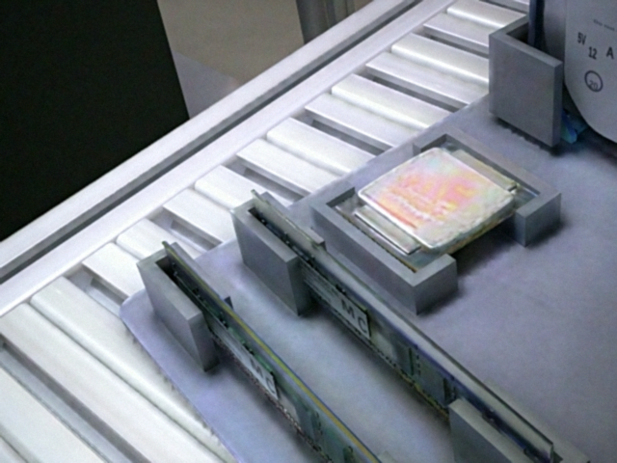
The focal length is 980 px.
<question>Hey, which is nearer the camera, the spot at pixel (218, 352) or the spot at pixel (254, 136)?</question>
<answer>The spot at pixel (218, 352).</answer>
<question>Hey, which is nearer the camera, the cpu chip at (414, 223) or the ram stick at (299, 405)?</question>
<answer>The ram stick.</answer>
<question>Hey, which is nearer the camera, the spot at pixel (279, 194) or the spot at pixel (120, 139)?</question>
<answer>The spot at pixel (279, 194).</answer>
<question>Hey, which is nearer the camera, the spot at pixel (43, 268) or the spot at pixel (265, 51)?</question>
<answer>The spot at pixel (43, 268).</answer>
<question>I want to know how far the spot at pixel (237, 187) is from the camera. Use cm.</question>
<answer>About 38.9 centimetres.</answer>
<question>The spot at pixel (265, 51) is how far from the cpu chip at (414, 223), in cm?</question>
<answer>About 153.1 centimetres.</answer>
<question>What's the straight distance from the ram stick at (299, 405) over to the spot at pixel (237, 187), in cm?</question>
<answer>About 14.2 centimetres.</answer>
